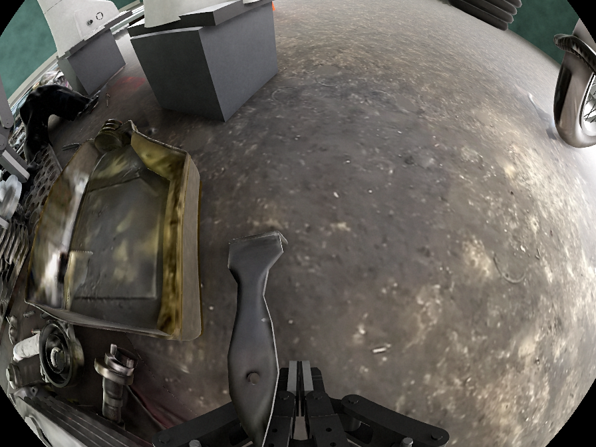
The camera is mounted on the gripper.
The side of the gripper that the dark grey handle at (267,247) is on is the left.
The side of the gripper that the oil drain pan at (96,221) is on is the left.
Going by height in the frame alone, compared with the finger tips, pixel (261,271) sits higher.
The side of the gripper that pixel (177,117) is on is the left.
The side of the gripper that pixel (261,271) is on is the left.
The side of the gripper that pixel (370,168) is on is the right.
